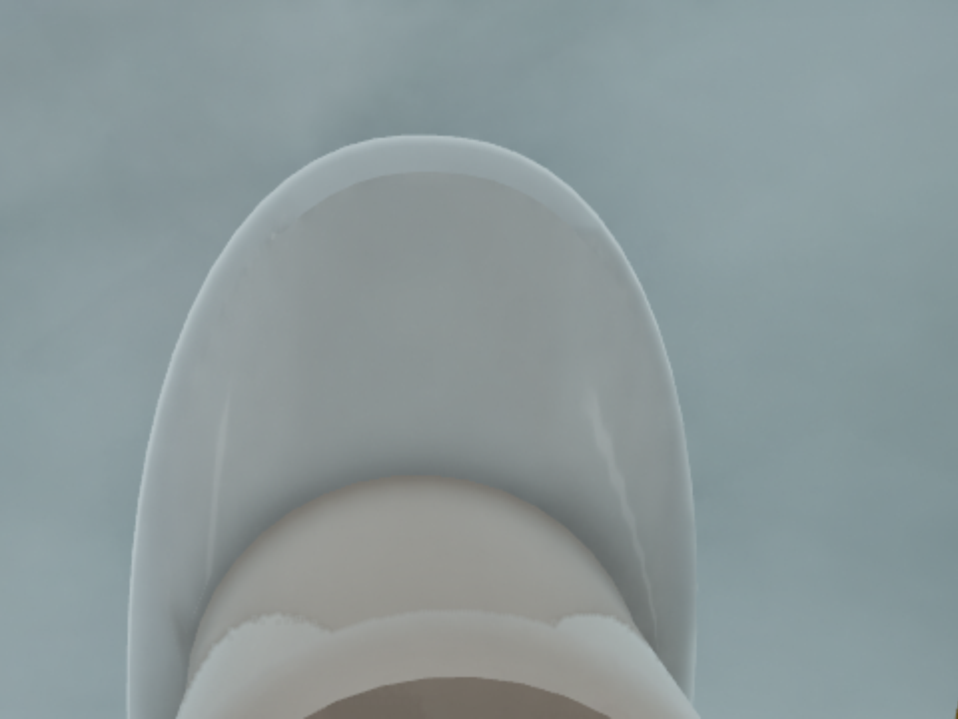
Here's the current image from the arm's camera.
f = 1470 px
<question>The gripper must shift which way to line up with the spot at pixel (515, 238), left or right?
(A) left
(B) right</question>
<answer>B</answer>
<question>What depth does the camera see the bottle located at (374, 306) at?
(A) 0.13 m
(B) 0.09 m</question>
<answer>B</answer>
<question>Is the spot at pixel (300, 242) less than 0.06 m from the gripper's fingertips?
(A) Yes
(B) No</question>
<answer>A</answer>
